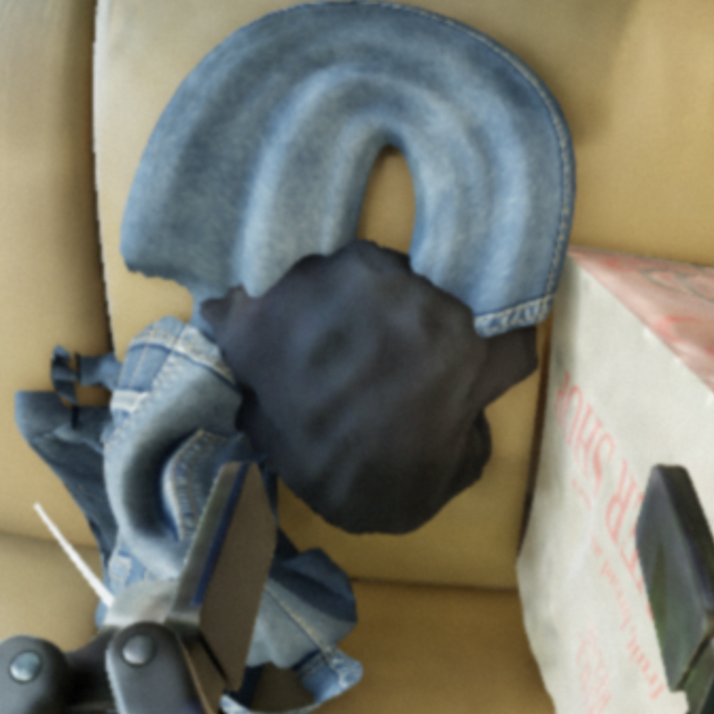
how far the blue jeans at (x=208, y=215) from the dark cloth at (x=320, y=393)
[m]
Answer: 0.121m
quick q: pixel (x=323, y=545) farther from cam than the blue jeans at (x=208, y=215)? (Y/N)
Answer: Y
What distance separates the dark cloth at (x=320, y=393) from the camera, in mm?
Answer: 342mm
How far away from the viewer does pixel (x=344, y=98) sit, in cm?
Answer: 32.2cm
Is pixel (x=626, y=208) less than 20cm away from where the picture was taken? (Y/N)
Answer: N
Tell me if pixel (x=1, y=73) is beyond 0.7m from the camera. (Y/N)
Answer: N
